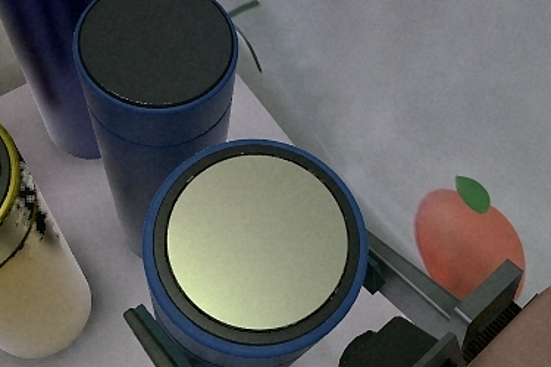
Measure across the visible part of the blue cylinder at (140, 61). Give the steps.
True size ≈ 6.2 cm
Edges: (75, 61), (237, 61)
Size in pixels = 237 − 75 = 162 px
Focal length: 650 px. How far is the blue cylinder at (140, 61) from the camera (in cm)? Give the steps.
Distance = focal length × true size ÷ size in pixels = 650 × 6.2 ÷ 162 = 24.9 cm
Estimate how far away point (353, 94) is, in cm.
44.2
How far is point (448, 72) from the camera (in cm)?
35.0
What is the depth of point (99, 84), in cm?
24.4
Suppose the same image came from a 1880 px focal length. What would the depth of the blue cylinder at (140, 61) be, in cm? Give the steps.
Distance = focal length × true size ÷ size in pixels = 1880 × 6.2 ÷ 162 = 72.0 cm
